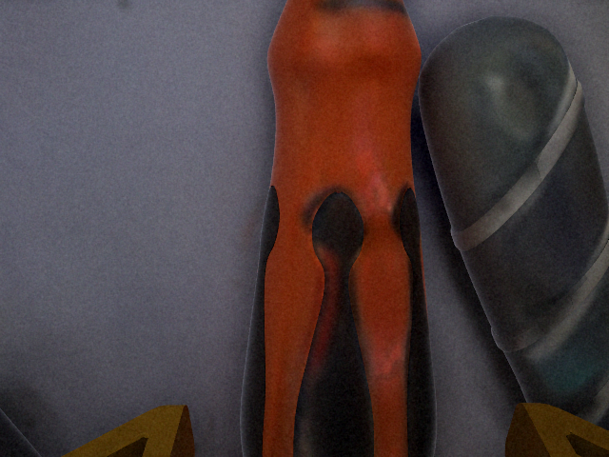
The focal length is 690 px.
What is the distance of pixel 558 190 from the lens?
0.348 ft

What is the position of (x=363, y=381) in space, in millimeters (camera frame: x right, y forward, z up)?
(9, 104, -23)

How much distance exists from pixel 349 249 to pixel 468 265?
2.8cm

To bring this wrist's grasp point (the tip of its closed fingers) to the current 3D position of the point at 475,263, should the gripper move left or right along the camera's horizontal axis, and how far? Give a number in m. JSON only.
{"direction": "right", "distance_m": 0.021}

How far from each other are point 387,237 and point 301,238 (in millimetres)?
13

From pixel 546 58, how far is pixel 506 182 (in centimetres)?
1.9

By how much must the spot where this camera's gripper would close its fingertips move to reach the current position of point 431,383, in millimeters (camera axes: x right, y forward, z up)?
(13, 5, 4)

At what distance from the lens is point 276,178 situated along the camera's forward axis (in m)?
0.110

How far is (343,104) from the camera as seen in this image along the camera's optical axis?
0.102 meters

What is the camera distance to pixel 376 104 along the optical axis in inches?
4.03

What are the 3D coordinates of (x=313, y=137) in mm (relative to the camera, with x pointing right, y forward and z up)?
(1, 104, 14)

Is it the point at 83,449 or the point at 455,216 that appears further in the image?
the point at 455,216

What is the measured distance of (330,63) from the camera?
3.93 inches

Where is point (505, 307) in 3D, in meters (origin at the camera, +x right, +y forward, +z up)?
(0.034, 0.116, -0.013)

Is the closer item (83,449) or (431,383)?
(83,449)

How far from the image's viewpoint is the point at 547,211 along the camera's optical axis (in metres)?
0.107

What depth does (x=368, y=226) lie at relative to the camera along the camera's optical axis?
0.340 ft

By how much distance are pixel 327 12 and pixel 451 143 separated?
0.028 m

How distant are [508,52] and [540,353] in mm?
50

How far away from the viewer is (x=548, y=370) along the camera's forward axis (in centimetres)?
11.7

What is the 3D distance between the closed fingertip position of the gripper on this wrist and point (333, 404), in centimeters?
0.6

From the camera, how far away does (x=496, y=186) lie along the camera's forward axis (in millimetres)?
107
